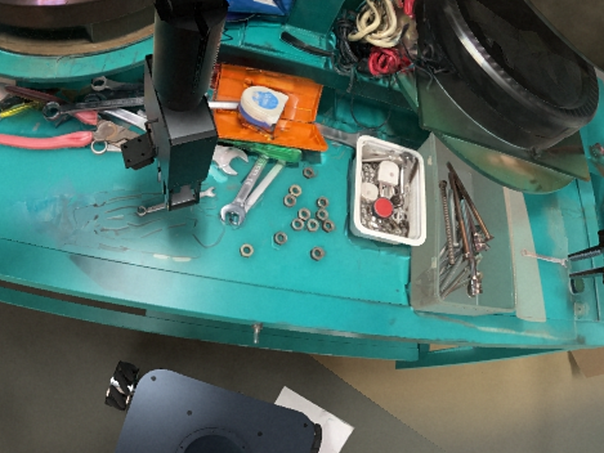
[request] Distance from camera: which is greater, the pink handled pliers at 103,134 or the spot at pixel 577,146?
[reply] It's the spot at pixel 577,146.
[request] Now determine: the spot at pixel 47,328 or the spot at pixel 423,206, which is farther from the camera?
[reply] The farther one is the spot at pixel 47,328.
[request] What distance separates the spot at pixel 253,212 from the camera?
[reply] 62.7 cm or so.
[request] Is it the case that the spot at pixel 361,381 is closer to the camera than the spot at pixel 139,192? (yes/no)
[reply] No.
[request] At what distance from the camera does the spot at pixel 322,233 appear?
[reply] Roughly 65.1 cm from the viewpoint.
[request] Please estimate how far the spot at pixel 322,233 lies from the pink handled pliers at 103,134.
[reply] Just about 34.0 cm.
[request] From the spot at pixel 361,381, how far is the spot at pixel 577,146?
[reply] They're about 106.7 cm apart.
